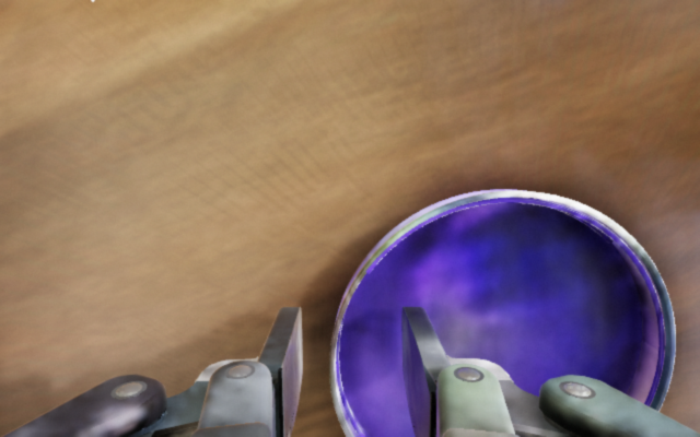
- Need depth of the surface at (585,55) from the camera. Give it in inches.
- Estimated at 5.0 in.
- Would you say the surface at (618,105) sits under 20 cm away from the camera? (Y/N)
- Y.
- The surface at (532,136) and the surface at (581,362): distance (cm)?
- They're about 7.4 cm apart.
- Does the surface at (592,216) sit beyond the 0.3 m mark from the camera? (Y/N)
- N.
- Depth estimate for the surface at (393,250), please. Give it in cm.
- 13.4 cm.
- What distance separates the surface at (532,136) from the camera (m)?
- That's 0.131 m.
